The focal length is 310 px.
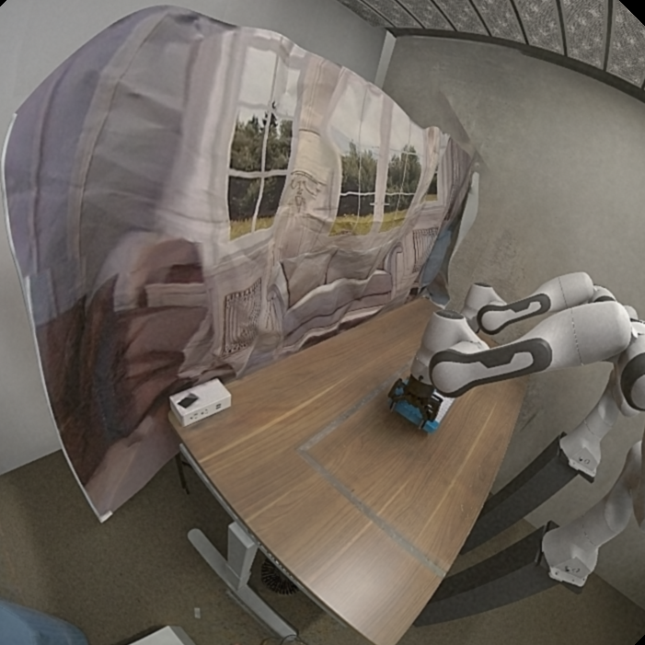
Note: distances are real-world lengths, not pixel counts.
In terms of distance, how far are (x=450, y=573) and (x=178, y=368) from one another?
5.396 ft

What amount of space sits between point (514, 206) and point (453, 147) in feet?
1.44

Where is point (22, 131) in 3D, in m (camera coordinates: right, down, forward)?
(-0.342, -0.226, 0.185)

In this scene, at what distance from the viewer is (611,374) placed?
0.78 meters

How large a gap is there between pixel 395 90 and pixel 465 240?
1010 mm

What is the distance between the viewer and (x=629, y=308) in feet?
2.09

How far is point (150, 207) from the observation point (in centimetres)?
43.2

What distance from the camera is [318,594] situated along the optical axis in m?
0.42

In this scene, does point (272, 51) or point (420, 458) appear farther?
point (420, 458)

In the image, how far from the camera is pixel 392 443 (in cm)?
78.3

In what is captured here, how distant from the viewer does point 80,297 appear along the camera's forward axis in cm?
39.0

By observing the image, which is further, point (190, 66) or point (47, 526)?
point (47, 526)

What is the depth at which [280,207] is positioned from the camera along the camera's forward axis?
0.67m

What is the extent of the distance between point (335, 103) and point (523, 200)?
1.15 metres

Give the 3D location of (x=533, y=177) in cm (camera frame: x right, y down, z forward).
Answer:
(102.5, -70.9, 115.2)

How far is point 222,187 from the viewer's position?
1.549 feet

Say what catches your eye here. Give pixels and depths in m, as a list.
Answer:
- white box (190,402): 0.669 m

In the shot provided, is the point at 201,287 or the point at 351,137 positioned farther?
the point at 351,137
